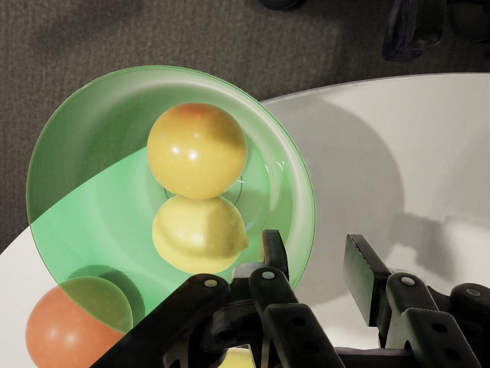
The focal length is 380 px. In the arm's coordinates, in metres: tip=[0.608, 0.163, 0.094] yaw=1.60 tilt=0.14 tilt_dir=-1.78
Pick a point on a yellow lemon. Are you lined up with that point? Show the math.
Yellow lemon: pixel (222, 233)
Spot straight below the gripper: (308, 231)
Gap right in the image ≈ -0.050 m
Gap up in the image ≈ -0.018 m
Image right, in the arm's axes = (cos(yaw), sin(yaw)) = (cos(1.60), sin(1.60)) = (-0.029, 1.000)
Image up, in the arm's axes = (-sin(yaw), cos(yaw)) = (-1.000, -0.029)
Move = gap right × image right + gap up × image up = -0.050 × (-0.029, 1.000) + (-0.018) × (-1.000, -0.029) = (0.019, -0.049) m
Goal = tip + move = (0.608, 0.163) + (0.019, -0.049) = (0.627, 0.114) m
Distance to move = √(0.019² + (-0.049)²) = 0.053 m
Lined up (within 0.02 m)? 0.053 ≥ 0.02, so no
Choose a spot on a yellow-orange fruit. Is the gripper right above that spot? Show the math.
Yellow-orange fruit: pixel (186, 165)
Spot straight below the gripper: (308, 231)
Gap right in the image ≈ -0.067 m
Gap up in the image ≈ 0.025 m
Image right, in the arm's axes = (cos(yaw), sin(yaw)) = (cos(1.60), sin(1.60)) = (-0.029, 1.000)
Image up, in the arm's axes = (-sin(yaw), cos(yaw)) = (-1.000, -0.029)
Move = gap right × image right + gap up × image up = -0.067 × (-0.029, 1.000) + 0.025 × (-1.000, -0.029) = (-0.023, -0.068) m
Goal = tip + move = (0.608, 0.163) + (-0.023, -0.068) = (0.585, 0.095) m
Distance to move = √((-0.023)² + (-0.068)²) = 0.072 m
Lined up (within 0.02 m)? 0.072 ≥ 0.02, so no
